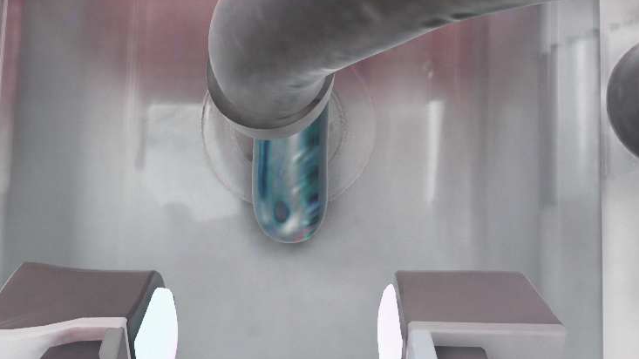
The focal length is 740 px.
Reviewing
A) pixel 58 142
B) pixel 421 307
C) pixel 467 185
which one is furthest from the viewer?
pixel 467 185

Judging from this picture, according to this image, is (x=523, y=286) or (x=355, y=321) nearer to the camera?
(x=523, y=286)

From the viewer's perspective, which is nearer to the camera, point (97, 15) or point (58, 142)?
point (58, 142)

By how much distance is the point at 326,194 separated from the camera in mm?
248

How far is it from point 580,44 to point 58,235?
16.9 centimetres

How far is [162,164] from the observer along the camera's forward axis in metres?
0.265

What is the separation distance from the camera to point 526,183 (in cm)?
21.6

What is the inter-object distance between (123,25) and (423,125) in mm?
114

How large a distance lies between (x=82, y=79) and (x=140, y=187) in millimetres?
42

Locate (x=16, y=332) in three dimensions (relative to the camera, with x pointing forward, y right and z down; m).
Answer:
(0.117, -0.048, 0.024)

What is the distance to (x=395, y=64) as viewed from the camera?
270 mm

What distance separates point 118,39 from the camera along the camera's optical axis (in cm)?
26.7

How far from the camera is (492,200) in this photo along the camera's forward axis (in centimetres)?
24.6

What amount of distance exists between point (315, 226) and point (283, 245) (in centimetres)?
2.3

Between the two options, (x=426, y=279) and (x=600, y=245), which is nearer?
(x=426, y=279)

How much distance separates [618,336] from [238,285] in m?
0.125

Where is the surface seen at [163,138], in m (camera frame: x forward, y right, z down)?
(0.266, -0.056, -0.015)

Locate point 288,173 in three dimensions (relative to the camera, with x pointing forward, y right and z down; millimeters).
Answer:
(238, -10, -2)

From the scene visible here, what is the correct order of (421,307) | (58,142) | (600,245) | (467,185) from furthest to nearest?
(467,185) → (58,142) → (600,245) → (421,307)

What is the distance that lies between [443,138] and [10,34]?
0.146m

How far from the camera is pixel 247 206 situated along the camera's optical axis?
0.264m

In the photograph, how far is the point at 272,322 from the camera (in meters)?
0.260

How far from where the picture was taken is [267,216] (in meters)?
0.241
